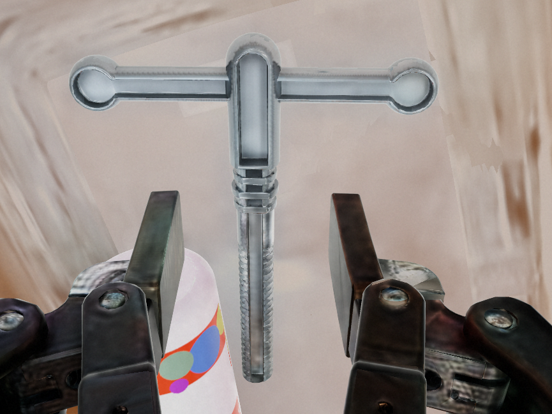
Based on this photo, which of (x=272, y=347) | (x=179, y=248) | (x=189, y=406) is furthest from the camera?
(x=272, y=347)

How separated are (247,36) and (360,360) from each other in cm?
11.3

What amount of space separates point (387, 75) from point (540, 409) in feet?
0.354

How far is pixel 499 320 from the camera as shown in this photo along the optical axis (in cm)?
11.1

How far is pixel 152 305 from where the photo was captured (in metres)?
0.122

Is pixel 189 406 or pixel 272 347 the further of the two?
pixel 272 347

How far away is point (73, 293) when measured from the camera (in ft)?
0.403

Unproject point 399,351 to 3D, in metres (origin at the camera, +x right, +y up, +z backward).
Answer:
(0.021, -0.025, -0.104)

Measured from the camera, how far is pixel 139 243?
0.133 metres

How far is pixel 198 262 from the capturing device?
0.218 meters

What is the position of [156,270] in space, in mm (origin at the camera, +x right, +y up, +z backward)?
(-25, -13, -124)

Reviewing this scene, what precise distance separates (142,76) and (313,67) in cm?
5.3

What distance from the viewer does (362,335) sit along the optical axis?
10.8 centimetres

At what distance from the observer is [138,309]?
0.110 metres

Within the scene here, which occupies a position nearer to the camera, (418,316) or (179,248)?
(418,316)

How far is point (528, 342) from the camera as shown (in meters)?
0.107
